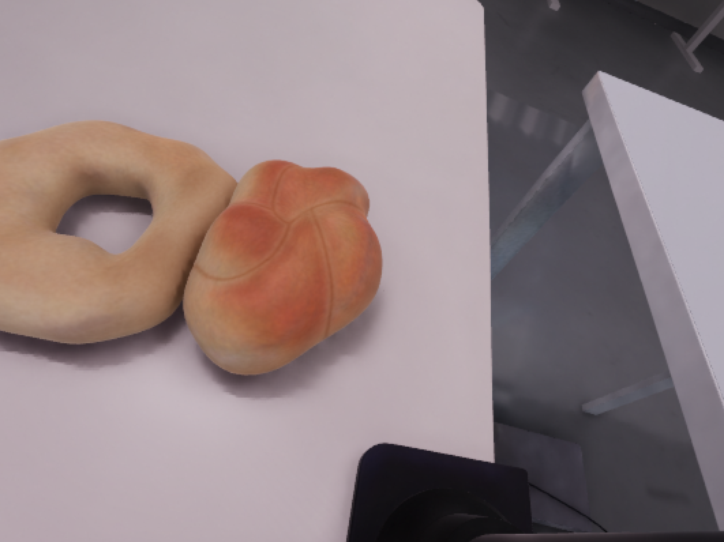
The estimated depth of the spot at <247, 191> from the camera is 0.161 m.
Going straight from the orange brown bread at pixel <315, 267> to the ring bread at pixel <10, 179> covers 0.117 m.
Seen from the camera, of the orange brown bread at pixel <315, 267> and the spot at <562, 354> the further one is the spot at <562, 354>.
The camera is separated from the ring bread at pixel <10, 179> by 0.149 m.
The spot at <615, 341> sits 1.237 m from the camera.
